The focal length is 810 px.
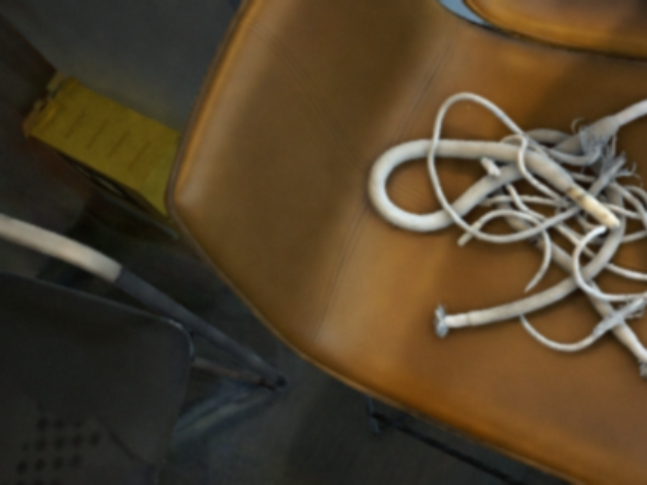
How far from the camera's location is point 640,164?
82.4cm

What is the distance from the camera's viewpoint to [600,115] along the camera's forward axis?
847 mm

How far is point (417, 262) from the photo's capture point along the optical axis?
85.5cm

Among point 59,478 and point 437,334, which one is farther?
point 59,478

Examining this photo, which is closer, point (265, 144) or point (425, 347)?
point (265, 144)

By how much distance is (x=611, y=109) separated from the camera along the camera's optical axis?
84.4 cm

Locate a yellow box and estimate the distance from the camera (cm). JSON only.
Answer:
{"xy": [132, 159], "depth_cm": 152.6}

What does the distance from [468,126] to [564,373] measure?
0.291 metres

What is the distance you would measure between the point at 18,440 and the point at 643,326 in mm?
871

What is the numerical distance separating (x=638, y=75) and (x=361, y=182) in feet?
1.020

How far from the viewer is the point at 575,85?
2.827ft

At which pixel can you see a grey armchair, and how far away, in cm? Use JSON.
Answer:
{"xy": [41, 400], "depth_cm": 118.5}

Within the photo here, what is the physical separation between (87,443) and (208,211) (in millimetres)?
629

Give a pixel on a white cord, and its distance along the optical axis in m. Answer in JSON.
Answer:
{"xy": [593, 153], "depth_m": 0.808}

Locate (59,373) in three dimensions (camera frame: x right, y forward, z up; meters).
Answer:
(-0.386, 1.192, -0.192)

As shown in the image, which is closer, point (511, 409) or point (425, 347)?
point (511, 409)

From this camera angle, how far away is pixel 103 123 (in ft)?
5.163

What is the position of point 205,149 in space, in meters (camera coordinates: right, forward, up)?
(-0.093, 0.642, 0.074)

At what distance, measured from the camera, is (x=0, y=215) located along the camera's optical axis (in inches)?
42.23

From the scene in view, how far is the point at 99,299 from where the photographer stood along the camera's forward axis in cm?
123.2

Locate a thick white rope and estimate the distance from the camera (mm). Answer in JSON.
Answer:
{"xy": [411, 150], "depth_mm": 862}
